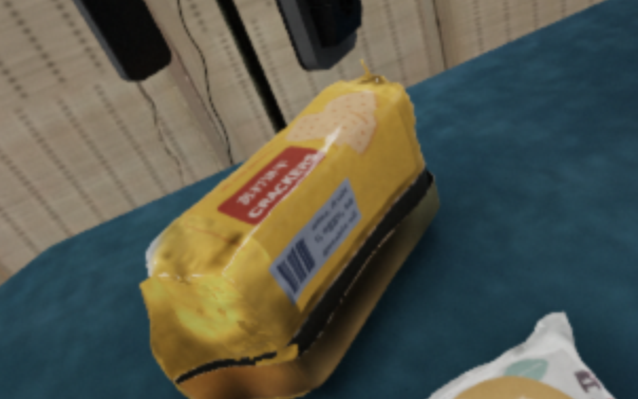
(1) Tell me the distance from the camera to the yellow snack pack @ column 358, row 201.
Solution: 7 inches
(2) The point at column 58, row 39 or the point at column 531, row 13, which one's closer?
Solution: The point at column 58, row 39
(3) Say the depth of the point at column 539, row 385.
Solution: 5 inches
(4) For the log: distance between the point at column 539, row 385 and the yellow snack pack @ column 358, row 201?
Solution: 4 inches
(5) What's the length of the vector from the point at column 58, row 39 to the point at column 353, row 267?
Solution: 32 inches
